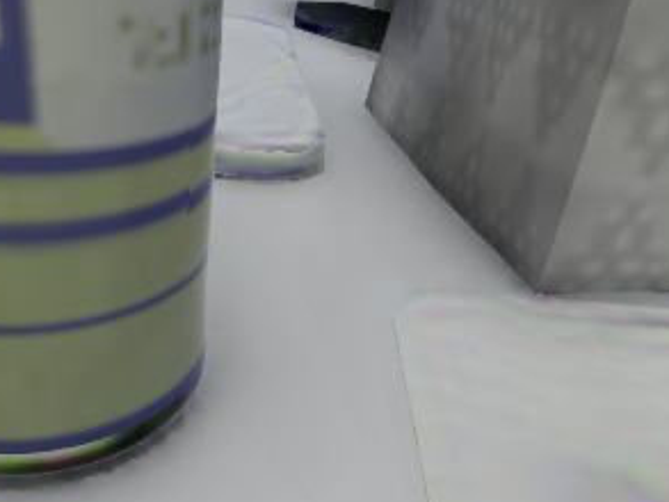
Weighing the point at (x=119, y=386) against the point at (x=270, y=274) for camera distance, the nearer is the point at (x=119, y=386).
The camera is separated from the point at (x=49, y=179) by 79 mm.
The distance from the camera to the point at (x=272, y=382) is 131 mm.
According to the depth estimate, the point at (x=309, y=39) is 419 mm from the camera.
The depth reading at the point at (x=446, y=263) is 183 mm.
